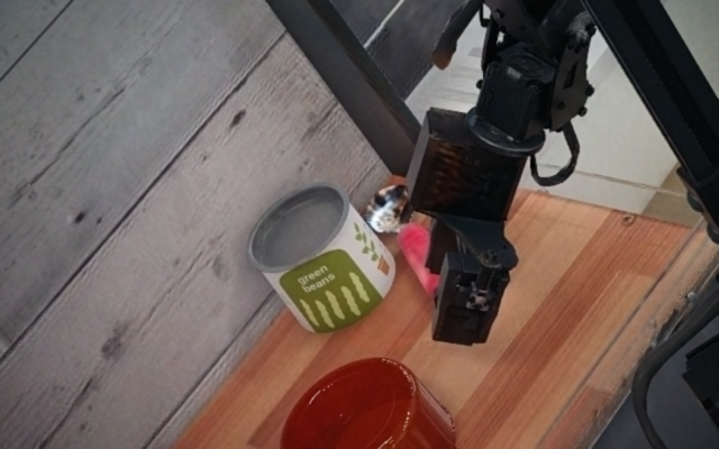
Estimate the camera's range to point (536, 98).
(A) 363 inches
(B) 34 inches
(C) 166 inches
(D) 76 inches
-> B
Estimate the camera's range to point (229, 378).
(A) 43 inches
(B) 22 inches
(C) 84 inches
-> A
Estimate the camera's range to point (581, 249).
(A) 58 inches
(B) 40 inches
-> B
